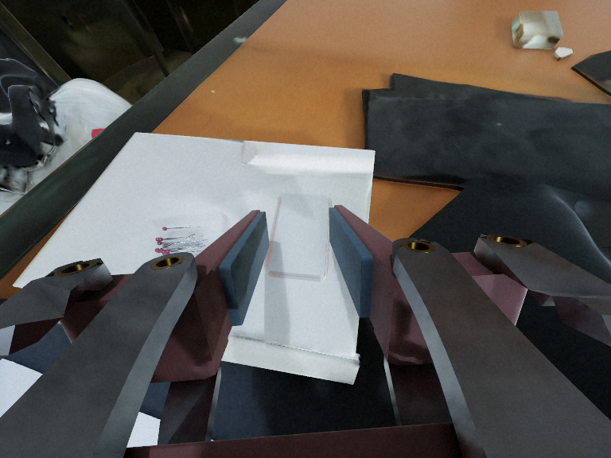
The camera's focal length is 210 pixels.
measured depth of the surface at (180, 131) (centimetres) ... 27
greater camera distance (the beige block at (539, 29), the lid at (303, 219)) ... beige block
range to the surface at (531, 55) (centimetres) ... 35
